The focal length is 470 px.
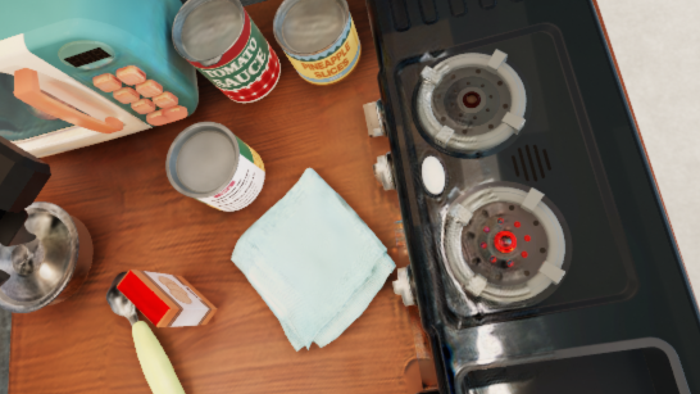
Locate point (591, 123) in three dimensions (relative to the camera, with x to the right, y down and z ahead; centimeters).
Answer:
(17.6, -5.3, 33.9)

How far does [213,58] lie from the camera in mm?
375

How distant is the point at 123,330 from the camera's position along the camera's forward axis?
1.395 feet

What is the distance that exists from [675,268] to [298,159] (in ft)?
0.98

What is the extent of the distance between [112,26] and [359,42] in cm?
20.5

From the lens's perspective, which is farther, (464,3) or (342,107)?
(342,107)

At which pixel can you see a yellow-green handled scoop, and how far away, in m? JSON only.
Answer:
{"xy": [171, 389], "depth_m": 0.386}

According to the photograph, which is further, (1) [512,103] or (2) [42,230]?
(2) [42,230]

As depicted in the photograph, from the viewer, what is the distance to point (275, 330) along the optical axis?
0.40m

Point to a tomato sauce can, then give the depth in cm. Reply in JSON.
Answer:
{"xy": [241, 68], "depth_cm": 40.1}

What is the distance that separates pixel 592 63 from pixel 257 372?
0.36 meters

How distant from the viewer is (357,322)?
1.258 feet

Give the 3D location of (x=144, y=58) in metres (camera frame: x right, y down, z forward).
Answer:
(-0.158, -0.107, 0.361)

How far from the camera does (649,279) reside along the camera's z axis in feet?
1.01

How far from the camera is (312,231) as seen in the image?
0.39 m

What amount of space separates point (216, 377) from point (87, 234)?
0.19m

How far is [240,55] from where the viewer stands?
38.8cm

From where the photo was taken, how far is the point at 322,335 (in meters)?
0.38

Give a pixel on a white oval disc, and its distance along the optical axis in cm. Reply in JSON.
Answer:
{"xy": [433, 167], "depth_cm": 35.4}

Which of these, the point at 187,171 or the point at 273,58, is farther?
the point at 273,58

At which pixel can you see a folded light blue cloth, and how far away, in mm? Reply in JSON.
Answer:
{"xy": [333, 276], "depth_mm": 386}
